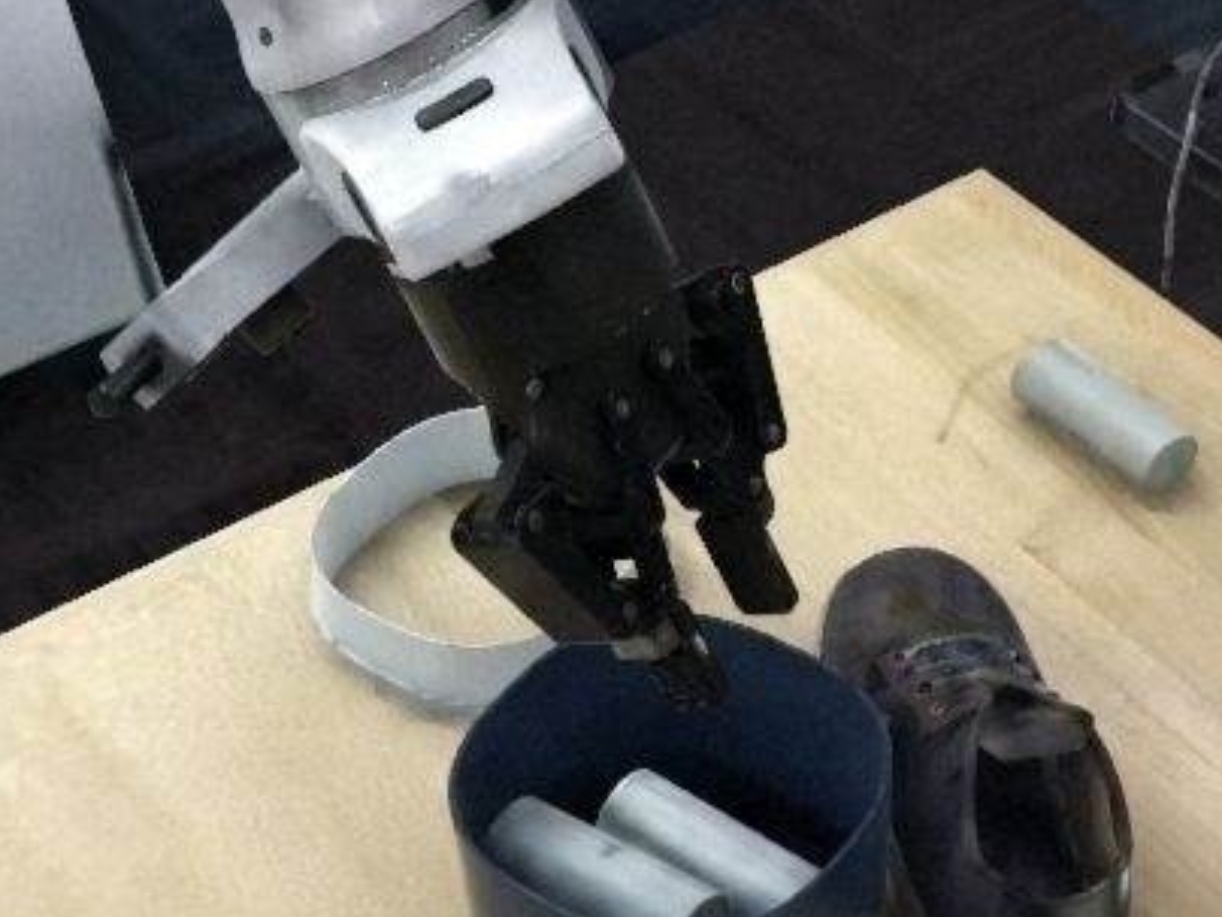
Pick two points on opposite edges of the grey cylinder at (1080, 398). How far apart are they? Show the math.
Actual size ≈ 8.5 cm
Opposite edges: (1022, 355), (1185, 477)
Apparent size = √((1185 − 1022)² + (477 − 355)²) = 204 px
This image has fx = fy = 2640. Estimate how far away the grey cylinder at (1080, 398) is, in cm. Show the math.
Distance = focal length × actual size ÷ apparent size = 2640 × 8.5 ÷ 204 = 110.0 cm
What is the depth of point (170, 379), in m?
0.755
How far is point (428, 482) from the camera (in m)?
1.091
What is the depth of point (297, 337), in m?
2.565
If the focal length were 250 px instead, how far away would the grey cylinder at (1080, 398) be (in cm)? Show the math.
Distance = focal length × actual size ÷ apparent size = 250 × 8.5 ÷ 204 = 10.4 cm
